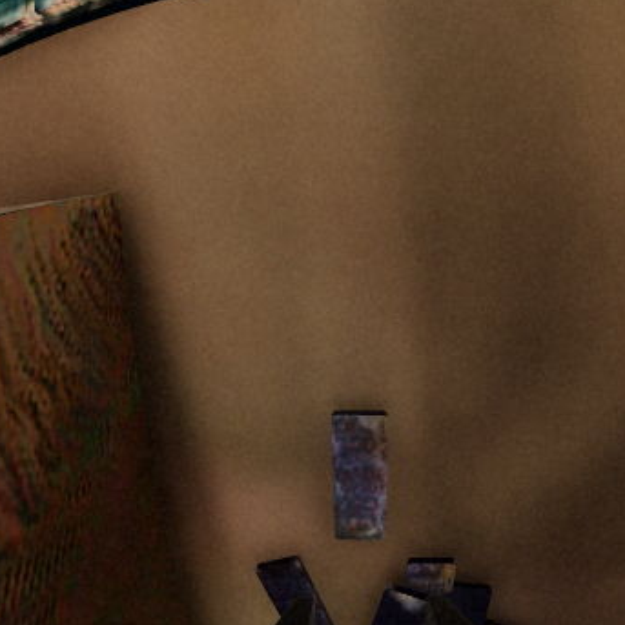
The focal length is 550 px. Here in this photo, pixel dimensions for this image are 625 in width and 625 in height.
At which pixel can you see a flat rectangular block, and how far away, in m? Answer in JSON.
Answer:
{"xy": [359, 487], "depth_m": 0.100}

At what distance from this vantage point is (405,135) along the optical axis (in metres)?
0.086

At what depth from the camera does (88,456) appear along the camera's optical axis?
2.94 inches

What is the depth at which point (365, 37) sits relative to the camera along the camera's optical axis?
0.083 meters

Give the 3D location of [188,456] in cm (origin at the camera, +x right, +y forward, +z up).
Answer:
(-2.5, 10.5, -2.8)

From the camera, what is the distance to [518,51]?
8.0cm

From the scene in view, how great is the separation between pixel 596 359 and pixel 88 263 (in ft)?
0.289

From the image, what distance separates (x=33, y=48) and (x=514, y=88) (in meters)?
0.085

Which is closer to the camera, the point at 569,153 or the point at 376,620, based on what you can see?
the point at 569,153

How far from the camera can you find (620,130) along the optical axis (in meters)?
0.081

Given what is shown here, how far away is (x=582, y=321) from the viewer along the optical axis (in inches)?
3.53

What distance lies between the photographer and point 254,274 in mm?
94

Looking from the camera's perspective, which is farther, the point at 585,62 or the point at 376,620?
the point at 376,620

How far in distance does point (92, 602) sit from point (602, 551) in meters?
0.102

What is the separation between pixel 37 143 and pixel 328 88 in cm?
5.4

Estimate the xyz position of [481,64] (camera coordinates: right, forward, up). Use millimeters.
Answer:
(26, 82, 41)

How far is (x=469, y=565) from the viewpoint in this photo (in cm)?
10.4

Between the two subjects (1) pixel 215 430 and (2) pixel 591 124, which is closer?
(2) pixel 591 124
